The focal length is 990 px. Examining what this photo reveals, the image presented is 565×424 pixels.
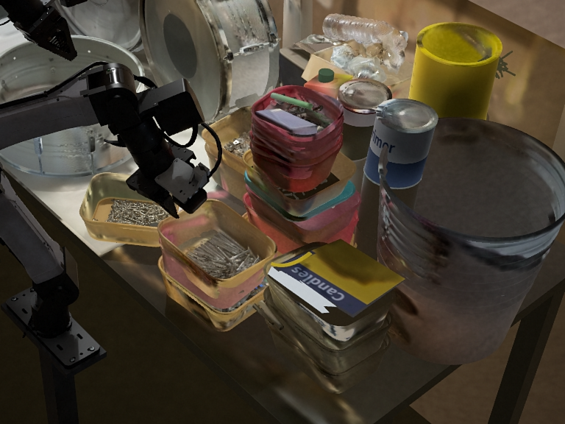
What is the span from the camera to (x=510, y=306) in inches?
65.26

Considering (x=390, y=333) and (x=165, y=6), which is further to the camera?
(x=165, y=6)

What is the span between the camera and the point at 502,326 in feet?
5.57

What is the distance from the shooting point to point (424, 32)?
1788mm

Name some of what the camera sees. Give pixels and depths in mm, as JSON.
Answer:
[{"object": "yellow can", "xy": [444, 48], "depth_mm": 1848}]

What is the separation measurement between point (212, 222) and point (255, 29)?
459 millimetres

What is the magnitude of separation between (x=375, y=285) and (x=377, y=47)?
0.56 m

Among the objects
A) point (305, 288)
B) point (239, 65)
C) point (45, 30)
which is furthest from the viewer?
point (239, 65)

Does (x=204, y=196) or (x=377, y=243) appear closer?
(x=204, y=196)

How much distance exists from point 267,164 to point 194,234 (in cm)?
22.3

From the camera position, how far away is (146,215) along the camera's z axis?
1966mm

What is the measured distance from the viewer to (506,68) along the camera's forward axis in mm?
1779

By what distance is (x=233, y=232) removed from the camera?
1.80m

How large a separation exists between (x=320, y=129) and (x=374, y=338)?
355 millimetres

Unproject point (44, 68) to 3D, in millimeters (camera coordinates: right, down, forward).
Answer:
(-539, -326, 2249)

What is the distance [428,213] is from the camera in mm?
1841

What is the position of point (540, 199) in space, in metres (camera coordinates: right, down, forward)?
(0.445, -0.022, 1.713)

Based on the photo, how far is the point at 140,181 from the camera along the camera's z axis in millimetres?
1549
